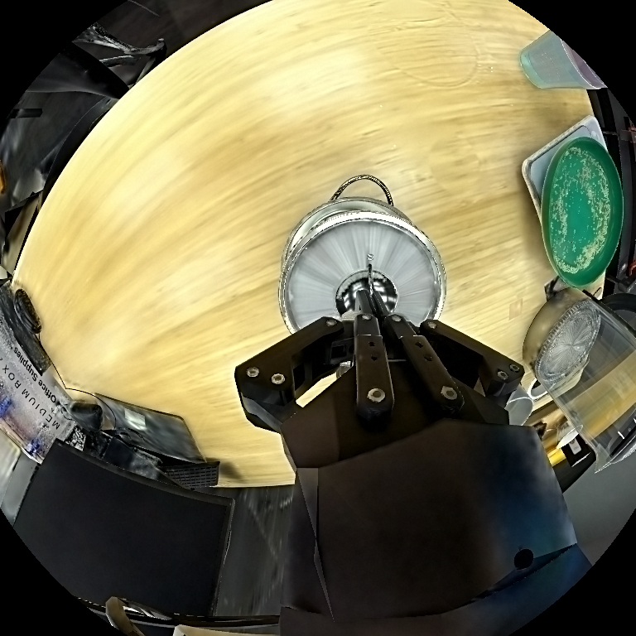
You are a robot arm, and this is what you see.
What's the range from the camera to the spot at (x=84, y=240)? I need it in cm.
roughly 23.5 cm
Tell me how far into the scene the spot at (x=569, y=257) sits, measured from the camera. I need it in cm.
roughly 20.2 cm
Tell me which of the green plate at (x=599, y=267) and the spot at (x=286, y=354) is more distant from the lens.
the green plate at (x=599, y=267)
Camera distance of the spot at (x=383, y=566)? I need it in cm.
roughly 2.5 cm
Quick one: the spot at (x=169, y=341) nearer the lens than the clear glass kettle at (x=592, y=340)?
no
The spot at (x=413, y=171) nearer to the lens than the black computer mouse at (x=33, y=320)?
yes
